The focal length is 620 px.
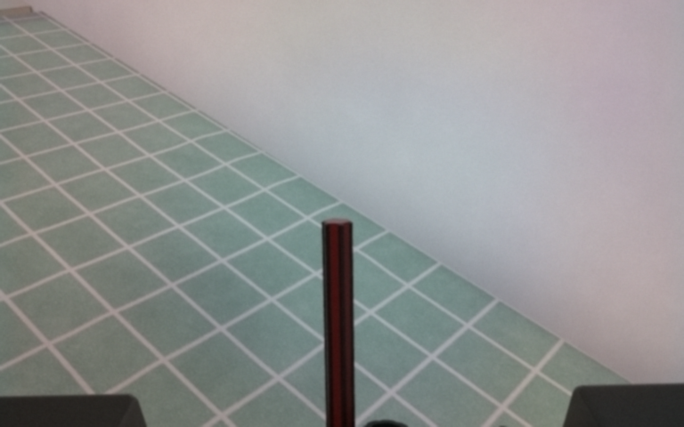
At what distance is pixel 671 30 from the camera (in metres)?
0.289

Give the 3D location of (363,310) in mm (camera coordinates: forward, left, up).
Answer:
(381, -14, -60)

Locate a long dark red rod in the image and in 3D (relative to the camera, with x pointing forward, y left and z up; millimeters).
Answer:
(336,293), at (153, 1, -20)

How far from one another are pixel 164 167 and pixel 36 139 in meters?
0.106

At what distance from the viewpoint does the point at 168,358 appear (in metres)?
0.327

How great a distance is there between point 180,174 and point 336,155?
0.399 ft

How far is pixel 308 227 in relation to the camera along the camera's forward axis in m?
0.443

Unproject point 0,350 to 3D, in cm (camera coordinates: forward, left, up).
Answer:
(31.6, 17.5, -7.1)

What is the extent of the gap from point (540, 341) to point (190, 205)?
256mm

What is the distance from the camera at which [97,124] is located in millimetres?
521

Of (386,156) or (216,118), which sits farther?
(216,118)

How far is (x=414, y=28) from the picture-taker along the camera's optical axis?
0.384m

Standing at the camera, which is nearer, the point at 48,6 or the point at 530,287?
the point at 530,287

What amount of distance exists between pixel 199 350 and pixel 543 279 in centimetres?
21.1

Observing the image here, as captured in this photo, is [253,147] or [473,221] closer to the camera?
[473,221]

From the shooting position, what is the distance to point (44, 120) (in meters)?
0.514

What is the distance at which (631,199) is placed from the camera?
1.079 feet

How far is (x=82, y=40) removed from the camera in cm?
66.6
